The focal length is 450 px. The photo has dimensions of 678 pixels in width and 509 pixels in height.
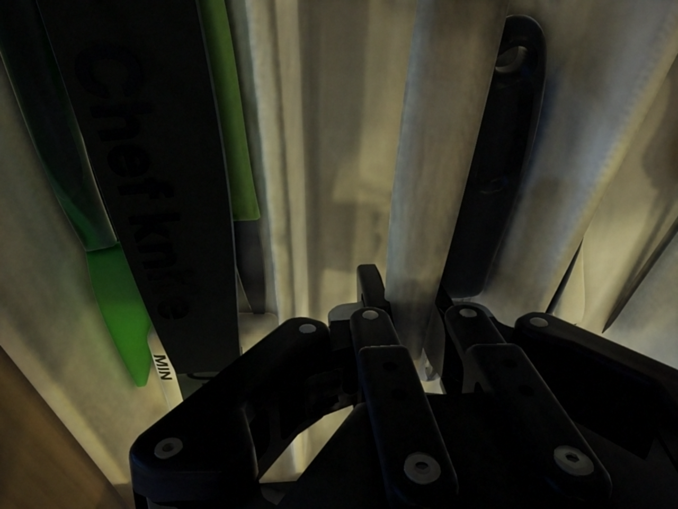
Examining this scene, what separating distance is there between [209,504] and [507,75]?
0.14 metres

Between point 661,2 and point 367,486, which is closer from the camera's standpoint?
point 367,486

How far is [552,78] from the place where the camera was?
0.14 metres

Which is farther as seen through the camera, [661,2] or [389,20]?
[389,20]

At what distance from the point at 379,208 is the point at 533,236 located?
2.31 inches

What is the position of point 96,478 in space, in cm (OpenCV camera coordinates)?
(-12.1, 11.2, 22.3)

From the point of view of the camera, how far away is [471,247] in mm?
173

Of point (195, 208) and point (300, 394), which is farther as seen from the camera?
point (195, 208)

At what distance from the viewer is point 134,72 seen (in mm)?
126

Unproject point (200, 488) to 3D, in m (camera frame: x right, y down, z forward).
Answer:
(-0.024, 0.041, 0.078)

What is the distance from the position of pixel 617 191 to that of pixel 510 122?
7.4 centimetres

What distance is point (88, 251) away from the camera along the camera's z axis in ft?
0.58

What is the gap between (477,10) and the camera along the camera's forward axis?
0.309 ft

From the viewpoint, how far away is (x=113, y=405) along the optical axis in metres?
0.21

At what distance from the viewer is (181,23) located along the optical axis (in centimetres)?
11.9

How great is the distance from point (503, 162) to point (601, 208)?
0.224ft

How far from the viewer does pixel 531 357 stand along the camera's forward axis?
0.12 metres
